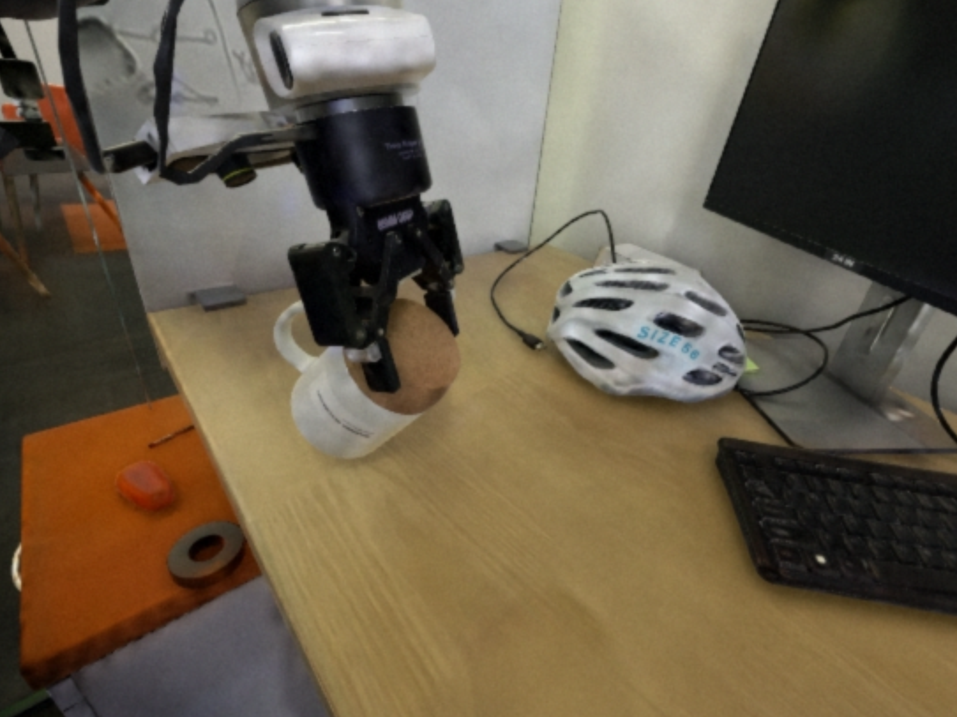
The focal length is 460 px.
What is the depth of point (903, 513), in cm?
38.4
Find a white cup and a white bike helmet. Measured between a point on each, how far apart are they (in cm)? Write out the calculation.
White cup: pixel (322, 407), depth ≈ 33.3 cm
White bike helmet: pixel (655, 329), depth ≈ 49.2 cm
Offset across the image ≈ 29.9 cm
Depth offset = 49.2 - 33.3 = 15.9 cm
Straight-line distance = sqrt(offset across the image^2 + depth offset^2) = sqrt(29.9^2 + 15.9^2) = 33.9 cm
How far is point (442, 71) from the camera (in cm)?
74.7
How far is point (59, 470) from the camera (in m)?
0.620
